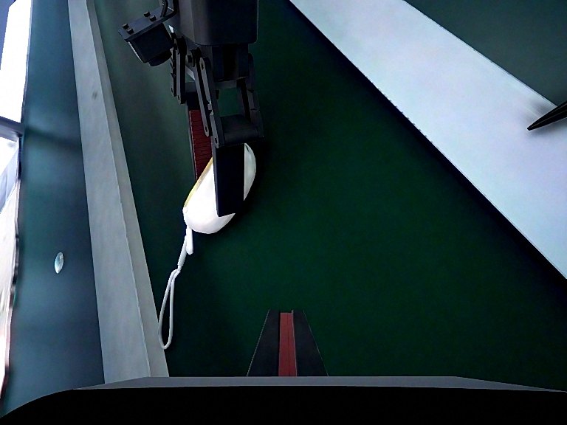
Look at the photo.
the white rounded casing at pixel x=204, y=200 or the spot at x=167, y=1 nearer to camera
Tell me briefly.

the spot at x=167, y=1

whats closer to the camera the spot at x=268, y=415 or the spot at x=166, y=18
Answer in a sentence.

The spot at x=268, y=415 is nearer the lens.

Is the distance from the camera to the spot at x=224, y=86 smaller than the distance from the camera to the spot at x=227, y=23? (Y/N)

N

The spot at x=185, y=392 and the spot at x=196, y=5: which one is nearer to the camera? Answer in a sentence.

I'd say the spot at x=185, y=392.

For the log: distance between the spot at x=268, y=415 and the white rounded casing at pixel x=204, y=200? Tell me briefly.

Around 12.3 inches.

